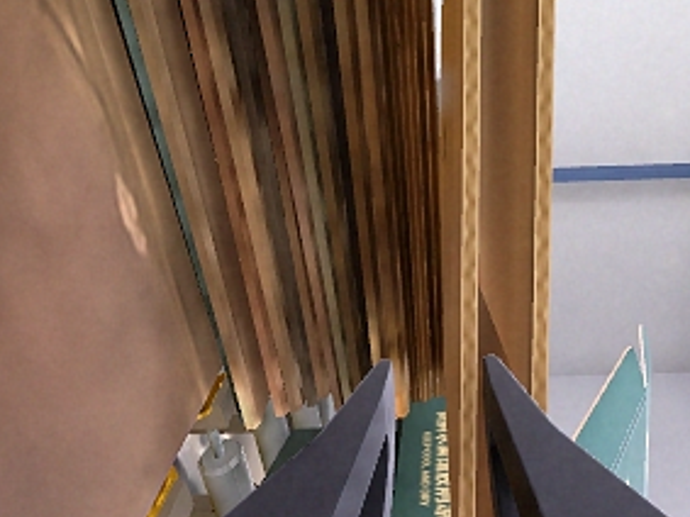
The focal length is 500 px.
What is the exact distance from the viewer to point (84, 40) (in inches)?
9.16

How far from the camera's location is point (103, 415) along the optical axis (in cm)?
25.6

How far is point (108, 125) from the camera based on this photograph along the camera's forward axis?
25.0cm

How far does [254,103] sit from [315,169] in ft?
0.145

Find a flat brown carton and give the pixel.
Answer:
(374, 96)

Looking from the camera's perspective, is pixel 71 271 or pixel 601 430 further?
pixel 601 430

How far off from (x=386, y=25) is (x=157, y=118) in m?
0.122

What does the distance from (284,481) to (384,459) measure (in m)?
0.037

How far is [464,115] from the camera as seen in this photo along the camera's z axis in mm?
115

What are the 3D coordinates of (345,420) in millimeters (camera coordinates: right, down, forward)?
(1, 25, 86)

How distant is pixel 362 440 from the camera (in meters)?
0.079

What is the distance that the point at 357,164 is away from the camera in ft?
0.799

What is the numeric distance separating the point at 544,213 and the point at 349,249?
183 millimetres

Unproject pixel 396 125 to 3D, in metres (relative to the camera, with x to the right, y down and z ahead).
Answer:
(0.028, -0.070, 0.253)

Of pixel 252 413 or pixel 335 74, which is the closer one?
pixel 335 74

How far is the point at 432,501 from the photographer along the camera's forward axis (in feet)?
1.197

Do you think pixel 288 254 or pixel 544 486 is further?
pixel 288 254

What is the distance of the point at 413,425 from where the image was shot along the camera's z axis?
1.488 feet
